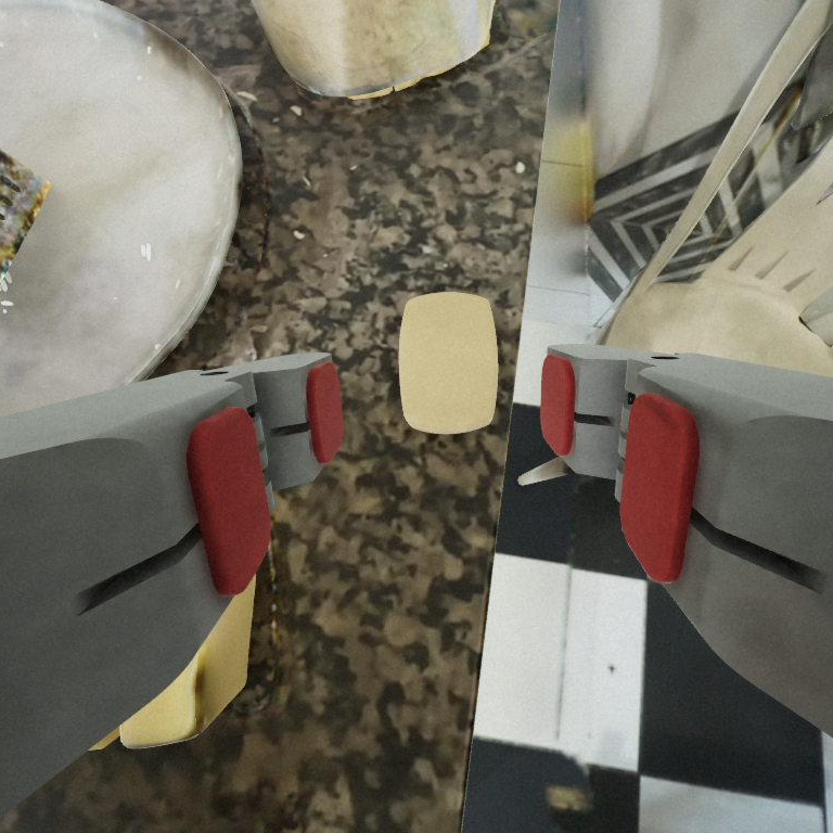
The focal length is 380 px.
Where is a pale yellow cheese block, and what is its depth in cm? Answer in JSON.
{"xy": [438, 360], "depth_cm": 20.1}
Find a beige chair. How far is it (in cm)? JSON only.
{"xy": [699, 316], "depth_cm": 64.2}
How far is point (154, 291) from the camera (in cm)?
22.9
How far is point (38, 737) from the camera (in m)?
0.042
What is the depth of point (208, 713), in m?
0.150
